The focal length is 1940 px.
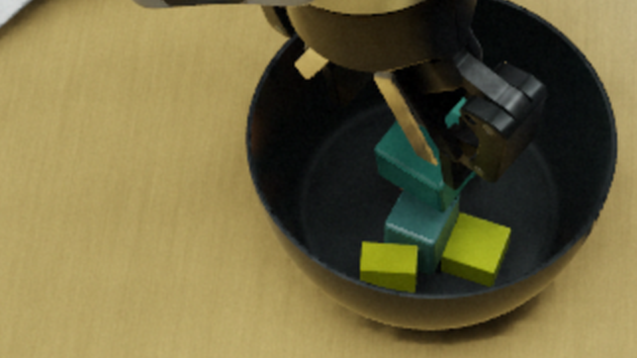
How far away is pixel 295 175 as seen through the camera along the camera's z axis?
947 mm

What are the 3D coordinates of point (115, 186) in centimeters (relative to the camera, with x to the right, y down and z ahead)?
(-9.9, 0.4, 95.6)

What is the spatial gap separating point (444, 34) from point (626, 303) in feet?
0.815

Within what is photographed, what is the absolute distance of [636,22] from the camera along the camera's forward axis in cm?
100.3

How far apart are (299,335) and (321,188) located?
0.078 metres

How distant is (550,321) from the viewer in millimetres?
913

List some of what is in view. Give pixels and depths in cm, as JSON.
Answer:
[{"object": "yellow-green block", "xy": [479, 262], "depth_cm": 90.8}, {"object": "grey-teal block", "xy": [412, 214], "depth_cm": 90.2}]

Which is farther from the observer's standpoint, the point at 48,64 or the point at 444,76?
the point at 48,64

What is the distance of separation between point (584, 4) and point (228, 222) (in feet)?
0.734

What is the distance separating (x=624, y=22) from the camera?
3.290 feet

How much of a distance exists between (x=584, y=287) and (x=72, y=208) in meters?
0.251

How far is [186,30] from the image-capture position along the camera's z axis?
3.294 ft

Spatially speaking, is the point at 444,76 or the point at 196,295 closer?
the point at 444,76

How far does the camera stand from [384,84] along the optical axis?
762 millimetres

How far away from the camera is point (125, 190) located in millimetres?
954

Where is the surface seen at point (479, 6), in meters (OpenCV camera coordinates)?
(0.077, -0.083, 0.932)

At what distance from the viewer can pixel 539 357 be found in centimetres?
90.3

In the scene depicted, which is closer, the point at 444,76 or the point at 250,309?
the point at 444,76
